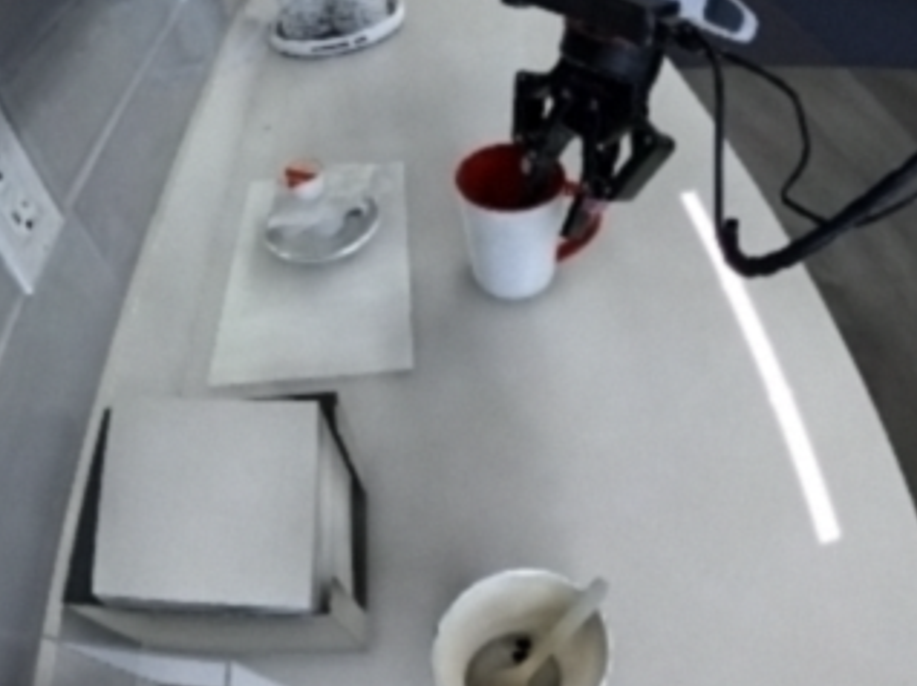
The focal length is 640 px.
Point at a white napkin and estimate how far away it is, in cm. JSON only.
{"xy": [301, 321], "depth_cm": 57.8}
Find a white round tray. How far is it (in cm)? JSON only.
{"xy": [335, 38], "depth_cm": 90.0}
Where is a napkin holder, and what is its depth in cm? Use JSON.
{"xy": [353, 629], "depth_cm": 34.4}
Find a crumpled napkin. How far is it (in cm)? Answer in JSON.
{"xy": [359, 183], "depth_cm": 60.8}
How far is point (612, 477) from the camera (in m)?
0.435
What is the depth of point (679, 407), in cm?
46.1
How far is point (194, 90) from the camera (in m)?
0.678
